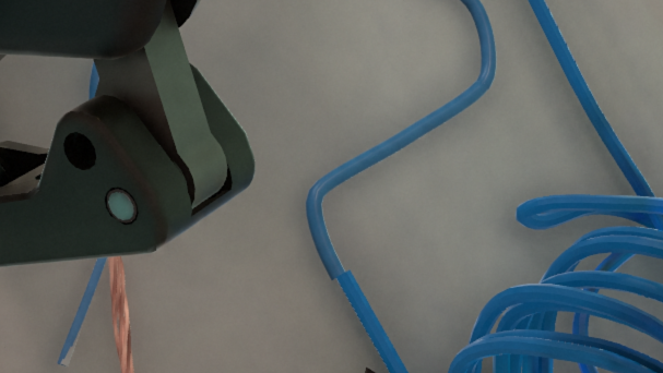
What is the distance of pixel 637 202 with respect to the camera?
409mm

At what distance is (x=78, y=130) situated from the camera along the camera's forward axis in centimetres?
25.1

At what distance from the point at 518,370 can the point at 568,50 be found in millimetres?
89

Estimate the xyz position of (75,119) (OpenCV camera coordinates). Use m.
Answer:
(-0.037, -0.010, 0.251)

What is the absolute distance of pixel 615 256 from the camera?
426 mm

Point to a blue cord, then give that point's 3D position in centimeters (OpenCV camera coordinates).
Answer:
(319, 229), at (-0.3, 1.0, 39.7)

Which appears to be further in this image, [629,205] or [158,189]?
[629,205]

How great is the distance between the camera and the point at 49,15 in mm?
250

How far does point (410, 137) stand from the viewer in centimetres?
41.4

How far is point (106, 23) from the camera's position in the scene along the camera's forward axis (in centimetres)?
24.6

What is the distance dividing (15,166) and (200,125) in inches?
1.82

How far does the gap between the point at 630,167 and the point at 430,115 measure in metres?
0.054

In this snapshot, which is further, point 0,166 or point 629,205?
point 629,205

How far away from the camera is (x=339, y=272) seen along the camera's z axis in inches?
15.59

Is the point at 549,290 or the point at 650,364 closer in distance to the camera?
the point at 650,364

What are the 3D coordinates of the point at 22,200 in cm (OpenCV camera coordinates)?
(-4.7, 0.2, 26.3)

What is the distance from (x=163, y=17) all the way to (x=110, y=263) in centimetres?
12.9

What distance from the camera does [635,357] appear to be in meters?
0.340
